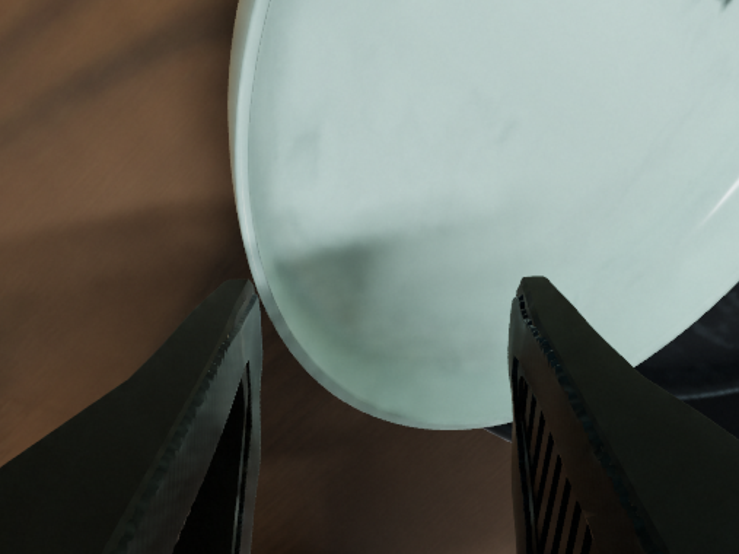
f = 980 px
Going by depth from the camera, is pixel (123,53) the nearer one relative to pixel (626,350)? yes
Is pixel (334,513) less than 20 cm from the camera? no
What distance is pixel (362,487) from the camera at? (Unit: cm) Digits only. 30.4
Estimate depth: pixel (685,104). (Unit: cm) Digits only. 24.0
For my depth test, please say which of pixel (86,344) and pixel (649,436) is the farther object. pixel (86,344)
